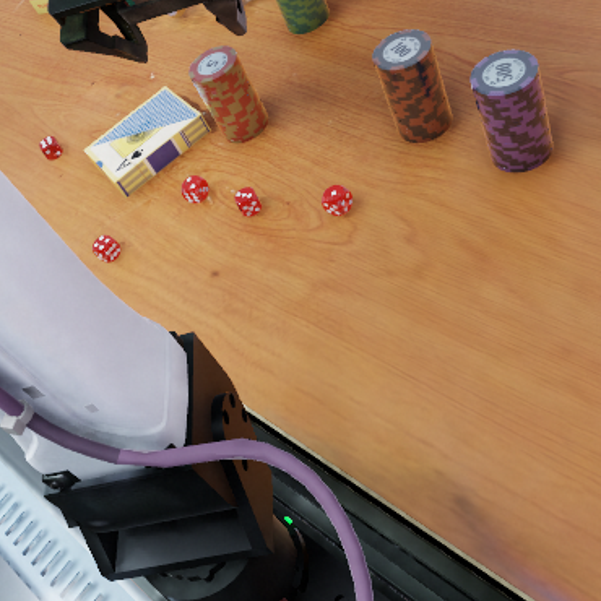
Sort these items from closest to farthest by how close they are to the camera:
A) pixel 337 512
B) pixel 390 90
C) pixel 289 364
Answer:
pixel 337 512 → pixel 289 364 → pixel 390 90

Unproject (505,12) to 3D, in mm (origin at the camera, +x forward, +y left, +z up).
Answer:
(667, -156, 220)

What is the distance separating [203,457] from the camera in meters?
0.308

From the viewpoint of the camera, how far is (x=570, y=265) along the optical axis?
20.40 inches

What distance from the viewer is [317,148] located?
65.2 centimetres

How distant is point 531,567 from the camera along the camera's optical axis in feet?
1.407

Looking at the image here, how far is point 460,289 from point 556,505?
145mm

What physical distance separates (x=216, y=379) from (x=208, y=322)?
21.0 centimetres

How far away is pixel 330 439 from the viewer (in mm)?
505

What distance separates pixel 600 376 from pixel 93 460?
27.8cm

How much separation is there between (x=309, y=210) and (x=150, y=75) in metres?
0.267

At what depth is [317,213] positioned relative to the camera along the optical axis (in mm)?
613

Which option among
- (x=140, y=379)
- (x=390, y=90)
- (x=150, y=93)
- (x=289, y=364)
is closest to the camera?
(x=140, y=379)

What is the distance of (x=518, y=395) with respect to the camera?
482mm

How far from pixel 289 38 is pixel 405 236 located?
0.265m

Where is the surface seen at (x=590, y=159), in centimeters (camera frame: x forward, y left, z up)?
(55.8, -18.2, 8.9)

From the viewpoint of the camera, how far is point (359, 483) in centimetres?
48.7

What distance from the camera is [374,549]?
473 mm

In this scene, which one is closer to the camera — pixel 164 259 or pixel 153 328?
pixel 153 328

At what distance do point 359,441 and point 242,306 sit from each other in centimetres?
13.7

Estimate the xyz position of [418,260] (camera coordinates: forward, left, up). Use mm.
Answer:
(558, -74, 26)

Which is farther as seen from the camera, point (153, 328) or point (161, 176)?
point (161, 176)
